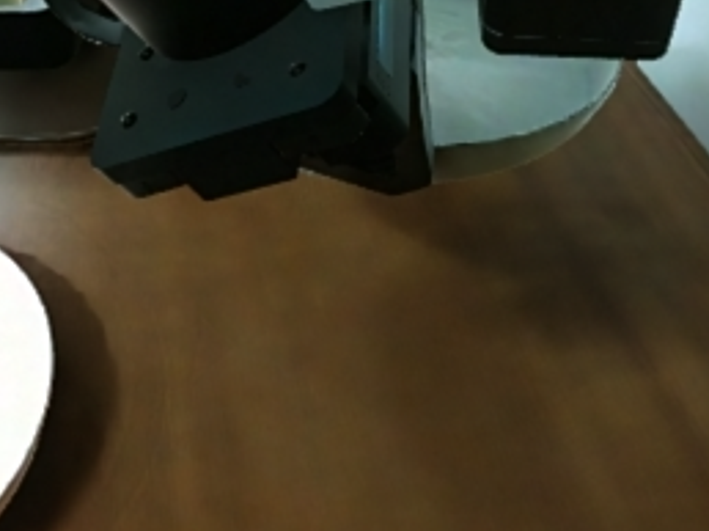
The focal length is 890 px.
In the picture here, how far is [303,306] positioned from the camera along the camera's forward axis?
0.363 meters

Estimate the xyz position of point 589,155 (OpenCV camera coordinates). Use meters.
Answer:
(0.120, -0.055, 0.440)

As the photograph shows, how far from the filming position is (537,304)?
0.365 meters

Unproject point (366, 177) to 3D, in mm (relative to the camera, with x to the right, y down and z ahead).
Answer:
(4, -26, 261)

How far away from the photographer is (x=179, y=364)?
339mm

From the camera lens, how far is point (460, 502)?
298mm

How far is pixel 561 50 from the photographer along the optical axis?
17.7cm

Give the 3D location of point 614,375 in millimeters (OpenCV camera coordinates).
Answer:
(101, 44, 337)

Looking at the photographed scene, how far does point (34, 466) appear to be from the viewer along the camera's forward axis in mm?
302

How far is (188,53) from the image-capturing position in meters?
0.187

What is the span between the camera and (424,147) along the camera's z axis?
0.245m

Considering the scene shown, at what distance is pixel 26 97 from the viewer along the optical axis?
462 mm
